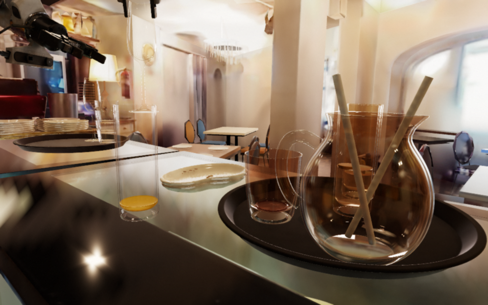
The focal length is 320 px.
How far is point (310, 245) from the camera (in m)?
0.39
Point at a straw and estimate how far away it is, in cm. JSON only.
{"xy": [343, 103], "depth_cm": 32.6}
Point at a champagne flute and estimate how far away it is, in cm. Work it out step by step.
Location: (141, 35)
Endpoints: (129, 52), (155, 52)
Apparent size = 155 − 129 = 26 px
Actual size ≈ 5.4 cm
Depth = focal length × actual size ÷ apparent size = 320 × 5.4 ÷ 26 = 66.5 cm
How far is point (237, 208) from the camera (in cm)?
51.1
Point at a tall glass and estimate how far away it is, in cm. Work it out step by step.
Location: (137, 207)
Endpoints: (134, 103), (137, 221)
Apparent size = √((137 − 134)² + (221 − 103)²) = 118 px
Actual size ≈ 16.7 cm
Depth = focal length × actual size ÷ apparent size = 320 × 16.7 ÷ 118 = 45.3 cm
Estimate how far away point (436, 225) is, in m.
0.46
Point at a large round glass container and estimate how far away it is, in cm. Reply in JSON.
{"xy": [380, 200], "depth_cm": 30.0}
